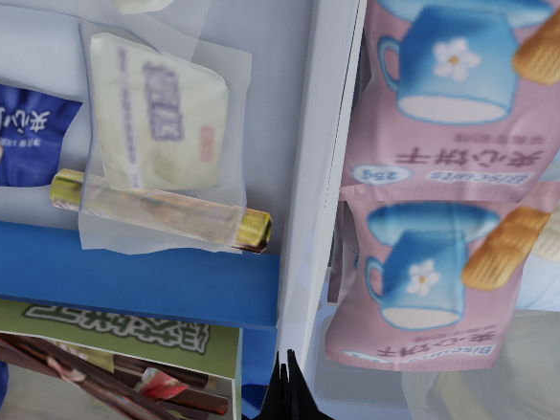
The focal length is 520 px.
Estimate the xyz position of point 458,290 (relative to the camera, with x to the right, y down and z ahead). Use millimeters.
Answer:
(71, 32, 208)

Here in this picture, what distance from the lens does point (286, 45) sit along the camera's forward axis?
0.265 meters

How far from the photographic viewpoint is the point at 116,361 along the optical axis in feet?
1.163

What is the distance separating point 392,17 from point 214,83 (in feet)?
0.383

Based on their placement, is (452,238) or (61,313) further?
(61,313)

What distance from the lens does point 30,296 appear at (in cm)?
29.1

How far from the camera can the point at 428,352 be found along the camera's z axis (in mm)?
239

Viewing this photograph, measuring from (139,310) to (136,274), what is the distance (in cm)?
3.0

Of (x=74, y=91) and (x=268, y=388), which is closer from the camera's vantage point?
(x=268, y=388)

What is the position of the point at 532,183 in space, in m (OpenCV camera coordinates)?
(0.090, -0.010, 0.186)

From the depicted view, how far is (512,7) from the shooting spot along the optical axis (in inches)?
6.13

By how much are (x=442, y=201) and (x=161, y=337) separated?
171 millimetres

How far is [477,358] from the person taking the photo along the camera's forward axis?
0.259 metres

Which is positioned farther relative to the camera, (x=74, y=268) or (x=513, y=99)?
(x=74, y=268)

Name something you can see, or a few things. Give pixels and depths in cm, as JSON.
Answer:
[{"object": "yellow snack tube", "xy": [249, 231], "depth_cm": 30.3}, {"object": "pink snack packet", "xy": [445, 301], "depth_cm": 21.0}]

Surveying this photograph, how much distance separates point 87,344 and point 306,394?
0.192 meters

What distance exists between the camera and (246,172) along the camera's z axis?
1.012ft

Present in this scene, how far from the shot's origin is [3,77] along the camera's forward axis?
283 millimetres
